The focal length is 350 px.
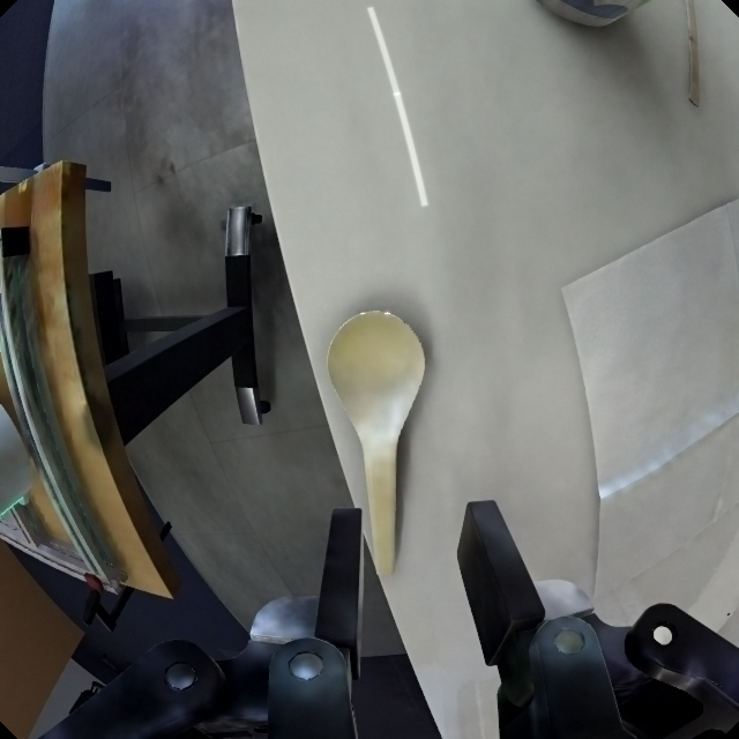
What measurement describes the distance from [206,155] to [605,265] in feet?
3.622

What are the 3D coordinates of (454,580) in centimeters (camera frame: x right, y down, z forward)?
(5.1, 12.5, 17.9)

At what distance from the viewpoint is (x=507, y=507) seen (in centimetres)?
15.9

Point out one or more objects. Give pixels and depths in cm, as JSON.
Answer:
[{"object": "spoon", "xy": [370, 344], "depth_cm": 12.8}]

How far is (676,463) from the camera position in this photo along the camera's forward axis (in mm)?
145

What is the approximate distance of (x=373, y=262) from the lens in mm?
123

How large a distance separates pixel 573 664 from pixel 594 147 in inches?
6.39

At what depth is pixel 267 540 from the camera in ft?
4.332

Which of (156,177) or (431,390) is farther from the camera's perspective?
(156,177)

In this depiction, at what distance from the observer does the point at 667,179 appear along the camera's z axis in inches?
3.99

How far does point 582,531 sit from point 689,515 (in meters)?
0.107

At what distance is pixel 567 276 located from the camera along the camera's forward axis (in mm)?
121

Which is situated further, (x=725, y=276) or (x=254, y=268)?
(x=254, y=268)

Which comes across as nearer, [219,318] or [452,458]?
[452,458]

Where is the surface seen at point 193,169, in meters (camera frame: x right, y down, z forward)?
(-0.533, -0.606, 0.851)

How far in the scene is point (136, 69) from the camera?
706 millimetres

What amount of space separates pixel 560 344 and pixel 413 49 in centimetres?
13.2

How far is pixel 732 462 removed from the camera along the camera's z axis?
5.80 inches
